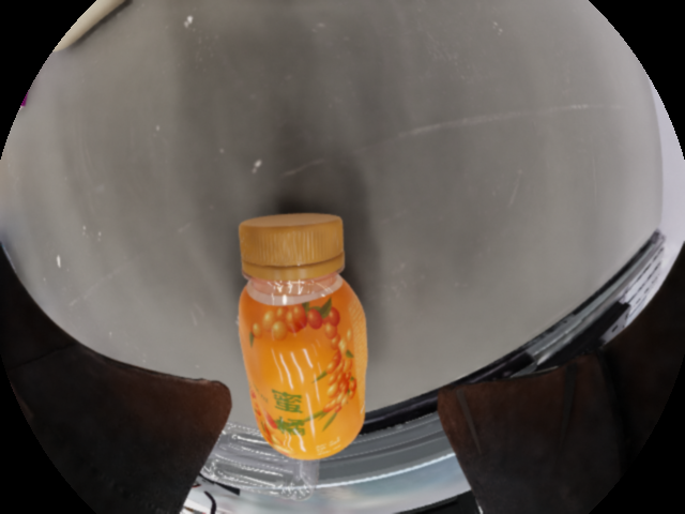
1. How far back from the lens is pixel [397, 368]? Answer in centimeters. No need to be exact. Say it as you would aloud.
Sixteen centimetres
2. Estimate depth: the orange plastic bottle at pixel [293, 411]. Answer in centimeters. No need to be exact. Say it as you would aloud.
Eight centimetres
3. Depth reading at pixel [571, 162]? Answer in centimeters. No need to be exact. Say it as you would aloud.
Eleven centimetres
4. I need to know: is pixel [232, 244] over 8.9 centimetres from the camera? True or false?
True
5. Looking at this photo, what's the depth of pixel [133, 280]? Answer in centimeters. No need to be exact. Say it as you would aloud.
Twelve centimetres
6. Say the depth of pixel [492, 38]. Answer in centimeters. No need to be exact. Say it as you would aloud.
Eight centimetres
